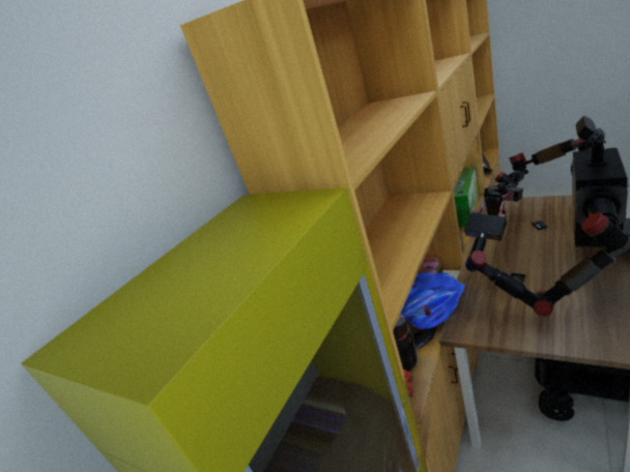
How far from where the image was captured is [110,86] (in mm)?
758

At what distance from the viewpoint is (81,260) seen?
28.24 inches

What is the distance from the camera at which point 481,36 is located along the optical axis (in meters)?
2.58

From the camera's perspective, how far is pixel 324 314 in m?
0.80

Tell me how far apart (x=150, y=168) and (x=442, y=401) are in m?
1.39

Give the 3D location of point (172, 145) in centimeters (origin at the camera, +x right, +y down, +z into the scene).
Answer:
(-31.0, -19.9, 87.3)

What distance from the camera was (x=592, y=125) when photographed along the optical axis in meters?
1.39

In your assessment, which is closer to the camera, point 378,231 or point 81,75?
point 81,75

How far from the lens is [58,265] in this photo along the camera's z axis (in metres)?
0.69

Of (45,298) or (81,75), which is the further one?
(81,75)

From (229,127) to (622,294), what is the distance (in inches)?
60.28

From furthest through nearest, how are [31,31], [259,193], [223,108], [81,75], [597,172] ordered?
[597,172] > [259,193] > [223,108] > [81,75] > [31,31]

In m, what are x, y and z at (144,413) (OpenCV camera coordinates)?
(-0.205, 0.215, 0.491)

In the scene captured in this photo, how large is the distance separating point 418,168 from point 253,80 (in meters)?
1.05

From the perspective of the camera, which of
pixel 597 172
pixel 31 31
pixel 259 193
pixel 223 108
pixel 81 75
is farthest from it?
pixel 597 172

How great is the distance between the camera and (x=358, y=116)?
1496 mm

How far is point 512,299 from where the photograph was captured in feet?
5.14

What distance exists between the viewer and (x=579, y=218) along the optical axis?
1.42 metres

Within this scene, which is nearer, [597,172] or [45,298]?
[45,298]

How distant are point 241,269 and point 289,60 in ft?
1.41

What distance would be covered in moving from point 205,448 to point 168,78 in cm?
72.9

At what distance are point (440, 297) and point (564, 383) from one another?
0.90 meters

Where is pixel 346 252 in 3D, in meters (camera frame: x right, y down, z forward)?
(0.073, 0.036, 0.879)
